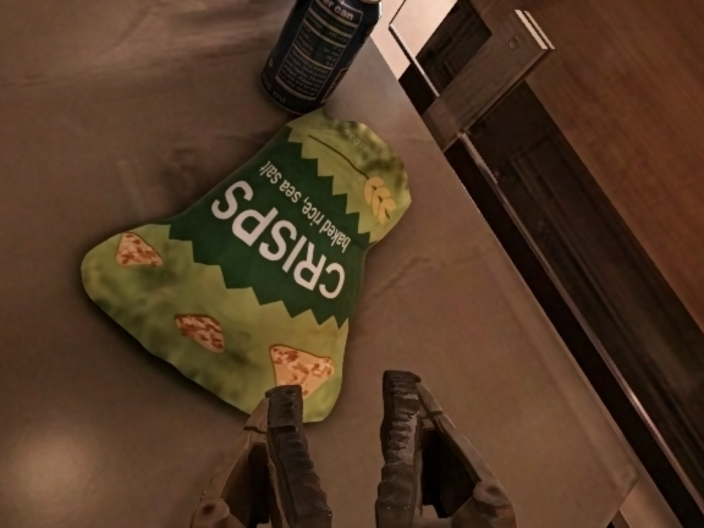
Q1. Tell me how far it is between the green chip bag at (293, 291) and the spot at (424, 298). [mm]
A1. 155

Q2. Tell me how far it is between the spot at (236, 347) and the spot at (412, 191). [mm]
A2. 256

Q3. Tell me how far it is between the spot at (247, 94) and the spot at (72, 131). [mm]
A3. 148

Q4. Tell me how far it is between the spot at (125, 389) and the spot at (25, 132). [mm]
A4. 180

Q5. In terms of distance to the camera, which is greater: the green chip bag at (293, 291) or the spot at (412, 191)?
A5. spot at (412, 191)

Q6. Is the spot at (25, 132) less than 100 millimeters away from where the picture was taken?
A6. no

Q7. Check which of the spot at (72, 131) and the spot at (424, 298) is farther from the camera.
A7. spot at (424, 298)

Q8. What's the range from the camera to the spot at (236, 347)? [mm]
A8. 262

